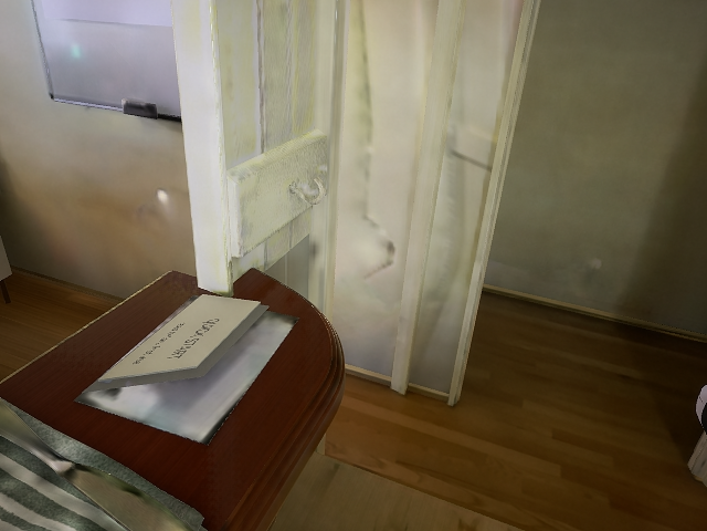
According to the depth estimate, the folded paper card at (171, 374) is 18.1 in from the camera.
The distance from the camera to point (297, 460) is 16.0 in.
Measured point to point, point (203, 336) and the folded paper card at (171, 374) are 2.2 in apart.
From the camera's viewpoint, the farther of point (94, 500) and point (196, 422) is point (196, 422).
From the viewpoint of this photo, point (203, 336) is 19.9 in away.
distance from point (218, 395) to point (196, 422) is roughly 1.3 in
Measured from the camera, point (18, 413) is 15.8 in away.
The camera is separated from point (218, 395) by 17.4 in.
